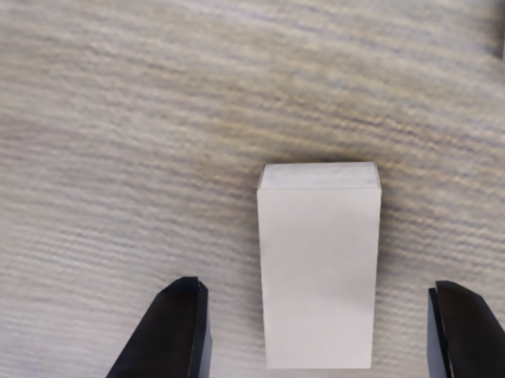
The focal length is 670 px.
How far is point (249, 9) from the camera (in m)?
0.158
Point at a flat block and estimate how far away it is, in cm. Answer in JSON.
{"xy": [310, 299], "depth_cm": 18.2}
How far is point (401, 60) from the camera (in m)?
0.164
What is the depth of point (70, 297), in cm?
20.1
